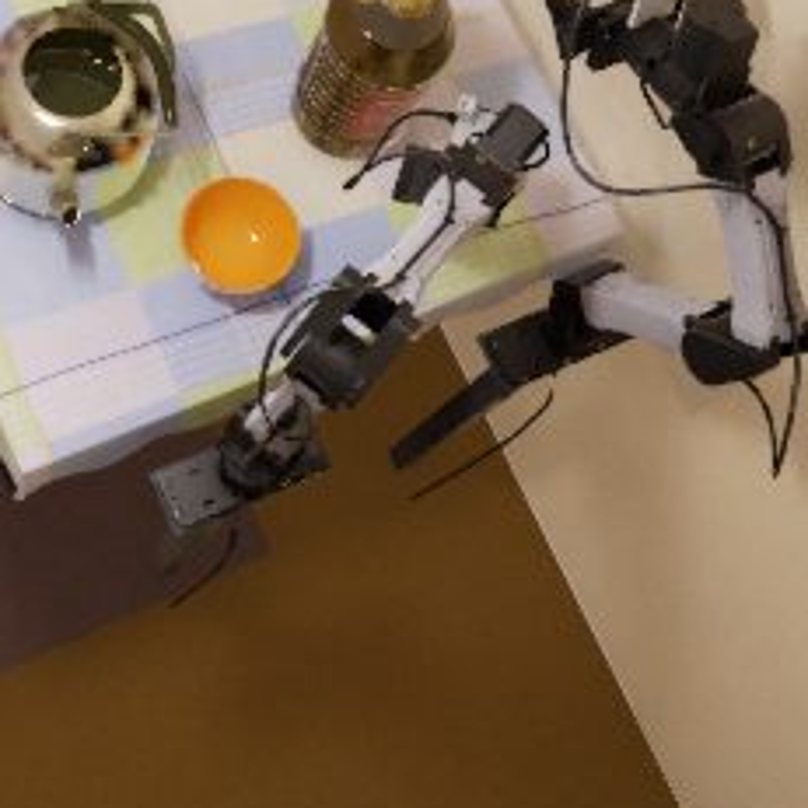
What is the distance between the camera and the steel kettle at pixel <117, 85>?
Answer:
Approximately 6.3 feet.
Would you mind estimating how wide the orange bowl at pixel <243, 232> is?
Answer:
Approximately 0.5 feet.
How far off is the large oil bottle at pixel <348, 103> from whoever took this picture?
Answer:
Approximately 5.9 feet.
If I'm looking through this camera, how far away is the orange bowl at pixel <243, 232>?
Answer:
Approximately 6.2 feet.
